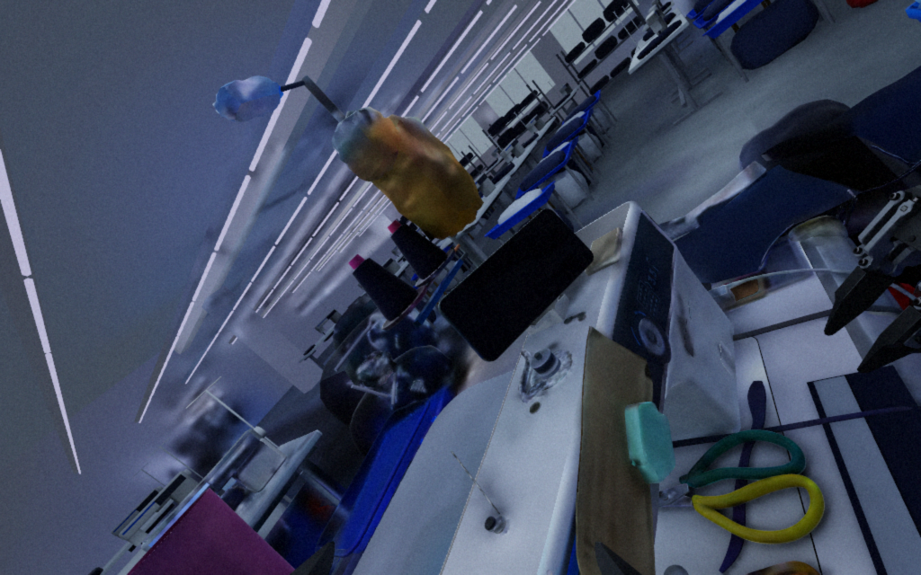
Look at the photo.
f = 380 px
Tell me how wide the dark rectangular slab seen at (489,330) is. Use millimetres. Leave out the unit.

74

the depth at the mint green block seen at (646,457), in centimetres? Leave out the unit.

24.8

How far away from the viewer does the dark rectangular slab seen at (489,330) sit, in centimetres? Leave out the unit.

35.2

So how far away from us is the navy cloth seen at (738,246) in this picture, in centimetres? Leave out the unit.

58.8

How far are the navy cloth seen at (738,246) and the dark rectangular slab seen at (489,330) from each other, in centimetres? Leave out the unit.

47.7

